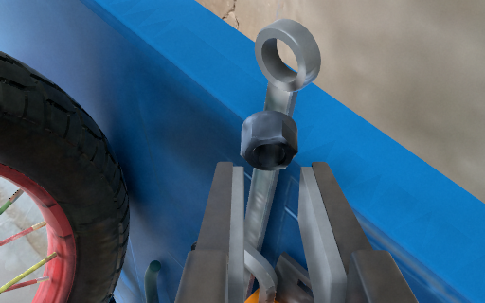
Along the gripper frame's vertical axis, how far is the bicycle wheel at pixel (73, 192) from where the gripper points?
Down 8.4 centimeters.
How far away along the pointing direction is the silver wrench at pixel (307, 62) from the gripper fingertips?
2.4 centimeters.
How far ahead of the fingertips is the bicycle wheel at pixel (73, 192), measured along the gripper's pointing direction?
15.3 centimeters.
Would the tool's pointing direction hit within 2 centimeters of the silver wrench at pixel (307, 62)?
No.
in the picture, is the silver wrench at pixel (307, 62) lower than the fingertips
No.
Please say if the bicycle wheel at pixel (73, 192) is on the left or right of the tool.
Left.
